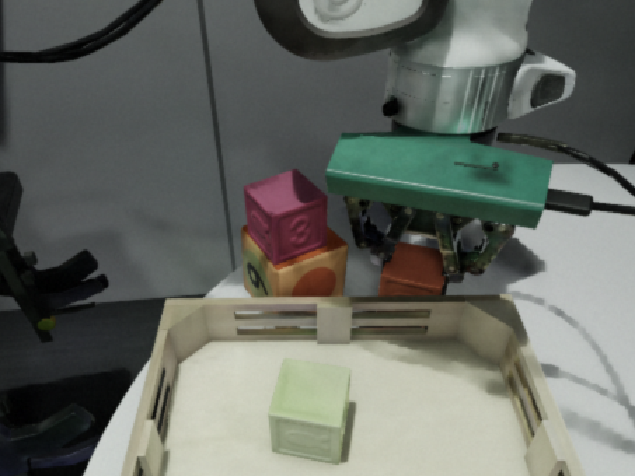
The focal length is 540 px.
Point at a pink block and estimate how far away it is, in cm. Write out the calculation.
Position in the image: (274, 202)
Opposite edges: (274, 175), (301, 255)
Span in pixels = √((301 - 274)² + (255 - 175)²) = 84 px
Actual span ≈ 7.3 cm
Distance = focal length × actual span / span in pixels = 540 × 7.3 / 84 = 46.9 cm
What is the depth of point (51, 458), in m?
0.52
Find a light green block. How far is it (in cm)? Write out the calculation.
Position in the image: (321, 394)
Opposite edges: (300, 457), (316, 362)
Span in pixels = √((316 - 300)² + (457 - 362)²) = 96 px
Actual span ≈ 7.3 cm
Distance = focal length × actual span / span in pixels = 540 × 7.3 / 96 = 41.1 cm
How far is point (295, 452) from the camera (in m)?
0.41
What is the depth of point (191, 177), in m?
1.38
